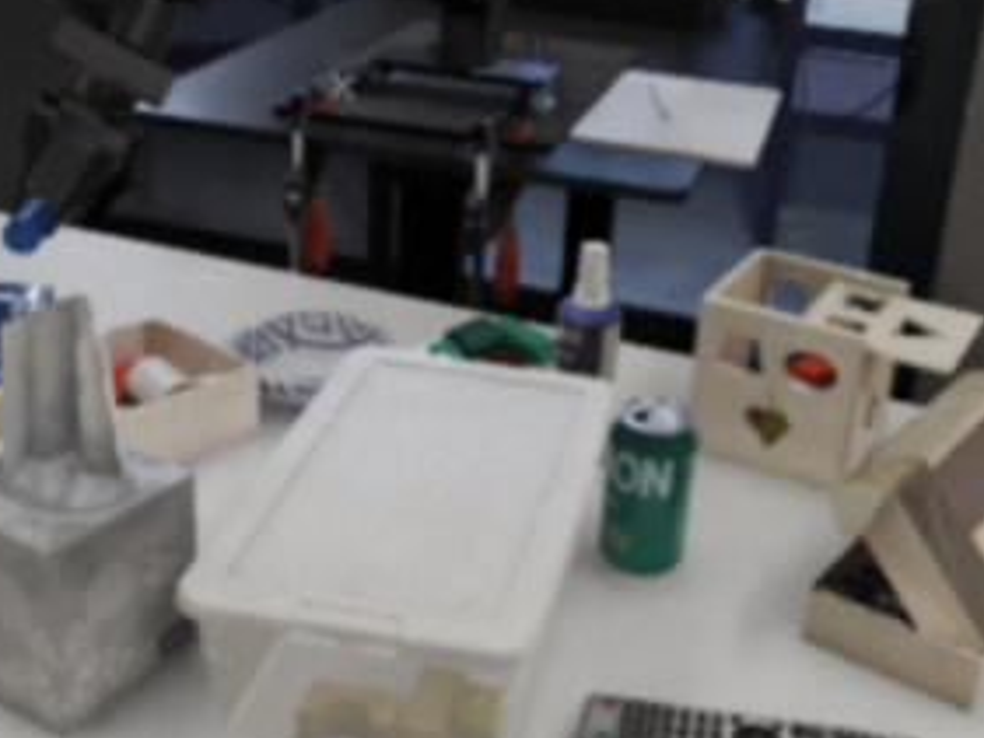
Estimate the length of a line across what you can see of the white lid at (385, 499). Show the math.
Real size ≈ 20.3 cm
Endpoints: (256, 478), (577, 531)
Apparent size = √((577 - 256)² + (531 - 478)²) = 325 px
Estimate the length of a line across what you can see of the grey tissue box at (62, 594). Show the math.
Real size ≈ 13.7 cm
Endpoints: (57, 504), (70, 733)
Apparent size = √((70 - 57)² + (733 - 504)²) = 229 px
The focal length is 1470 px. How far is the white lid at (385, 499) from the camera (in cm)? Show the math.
Distance = focal length · real size / apparent size = 1470 · 20.3 / 325 = 91.8 cm
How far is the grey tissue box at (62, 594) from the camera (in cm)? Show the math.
Distance = focal length · real size / apparent size = 1470 · 13.7 / 229 = 87.9 cm
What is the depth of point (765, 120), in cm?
164.4
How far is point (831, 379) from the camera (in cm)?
125.7
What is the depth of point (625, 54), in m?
1.860
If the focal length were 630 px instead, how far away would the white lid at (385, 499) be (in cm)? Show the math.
Distance = focal length · real size / apparent size = 630 · 20.3 / 325 = 39.4 cm
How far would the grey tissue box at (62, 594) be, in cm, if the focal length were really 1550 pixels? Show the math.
Distance = focal length · real size / apparent size = 1550 · 13.7 / 229 = 92.7 cm
